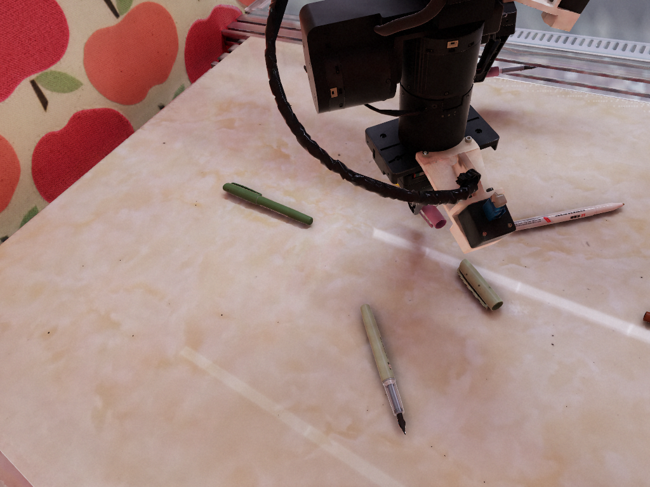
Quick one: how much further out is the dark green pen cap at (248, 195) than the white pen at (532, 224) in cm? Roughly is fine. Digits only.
10
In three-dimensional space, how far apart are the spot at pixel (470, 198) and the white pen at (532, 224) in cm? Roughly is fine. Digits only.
16
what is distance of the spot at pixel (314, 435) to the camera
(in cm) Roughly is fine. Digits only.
39
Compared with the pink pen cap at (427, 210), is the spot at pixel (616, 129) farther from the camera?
yes
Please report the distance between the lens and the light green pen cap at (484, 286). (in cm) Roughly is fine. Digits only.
44
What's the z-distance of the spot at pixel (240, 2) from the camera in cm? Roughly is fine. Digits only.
92
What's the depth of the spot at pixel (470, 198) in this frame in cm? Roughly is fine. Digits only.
35
